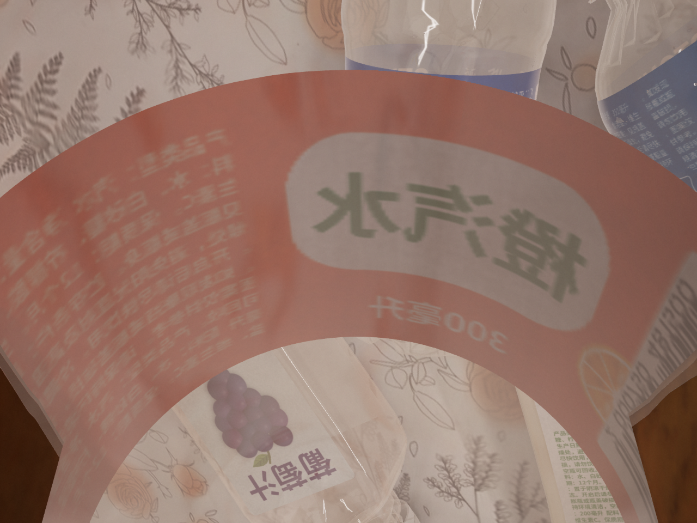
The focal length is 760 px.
Q1. From the camera, how far is the spot at pixel 25,464?
A1. Approx. 65 mm.

Q2. Would you say the spot at pixel 6,491 lies more than 100 mm from where the camera is? Write 1 for yes and 0 for no.
A2. 0

Q3. Would you say the spot at pixel 13,411 lies more than 30 mm from where the camera is? Write 1 for yes and 0 for no.
A3. 1

Q4. Quick one: depth of the spot at pixel 28,492?
A4. Approx. 65 mm.

Q5. How far are the spot at pixel 13,411 and the spot at pixel 28,492 from each other?
A5. Approx. 8 mm.

Q6. What depth would a depth sensor at the camera report for the spot at pixel 691,438?
A6. Approx. 61 mm.

Q7. What's the camera depth reading for the spot at pixel 677,472?
A7. Approx. 63 mm.

Q8. In three-dimensional space, how far apart are the spot at pixel 677,472 and the spot at pixel 25,464?
A8. Approx. 55 mm.

